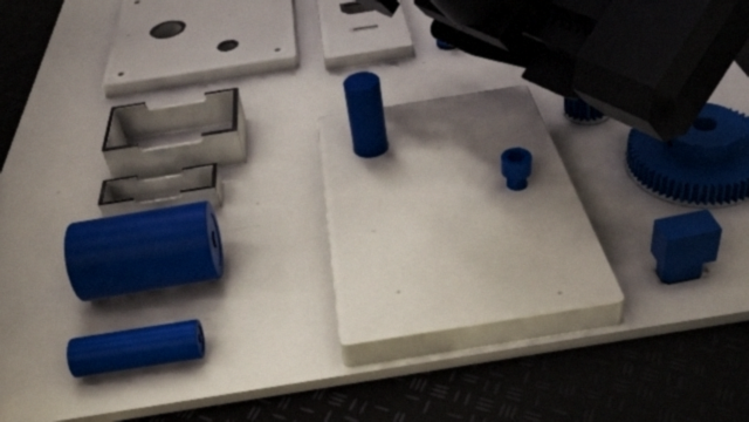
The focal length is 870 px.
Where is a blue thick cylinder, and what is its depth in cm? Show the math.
Location: (119, 270)
Opposite edges: (65, 264), (221, 238)
Apparent span = sqrt((221 - 65)**2 + (264 - 238)**2) = 158 px
Physical span ~ 6.2 cm
Distance = focal length * physical span / apparent span = 870 * 6.2 / 158 = 34.1 cm
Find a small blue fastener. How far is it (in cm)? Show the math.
Location: (512, 162)
Opposite edges: (516, 147), (516, 191)
Apparent span = 191 - 147 = 44 px
Physical span ~ 1.8 cm
Distance = focal length * physical span / apparent span = 870 * 1.8 / 44 = 35.6 cm
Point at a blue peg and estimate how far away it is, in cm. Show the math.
Location: (373, 124)
Opposite edges: (360, 72), (373, 156)
Apparent span = sqrt((373 - 360)**2 + (156 - 72)**2) = 85 px
Physical span ~ 3.9 cm
Distance = focal length * physical span / apparent span = 870 * 3.9 / 85 = 39.9 cm
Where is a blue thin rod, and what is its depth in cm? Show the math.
Location: (116, 348)
Opposite edges: (66, 359), (204, 338)
Apparent span = sqrt((204 - 66)**2 + (359 - 338)**2) = 140 px
Physical span ~ 5.2 cm
Distance = focal length * physical span / apparent span = 870 * 5.2 / 140 = 32.3 cm
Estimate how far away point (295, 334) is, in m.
0.341
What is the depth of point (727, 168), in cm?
37.2
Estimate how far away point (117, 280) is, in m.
0.351
